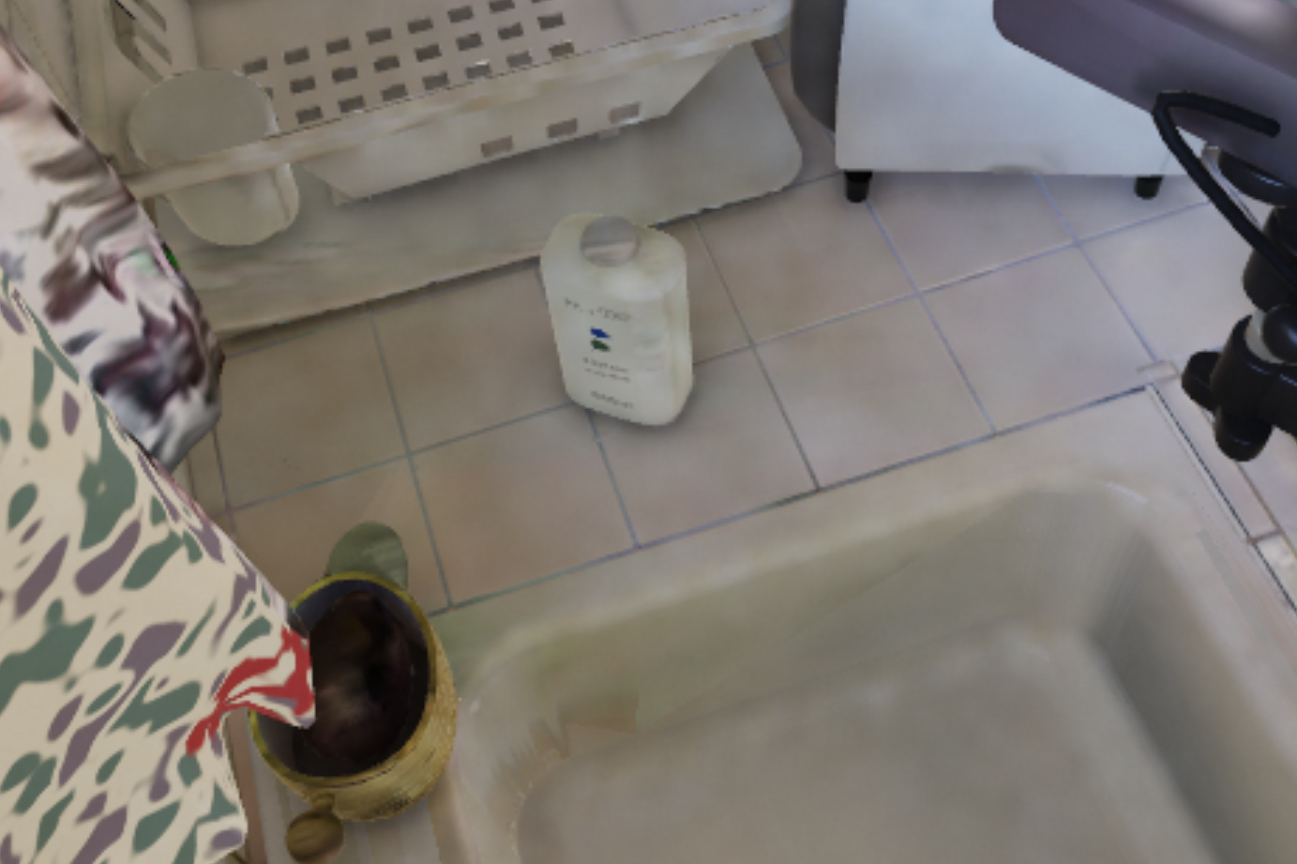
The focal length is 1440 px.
The white soap bottle is roughly 78 mm across.
Between the white soap bottle and the white dish rack, the one that lies farther from the camera is the white dish rack.
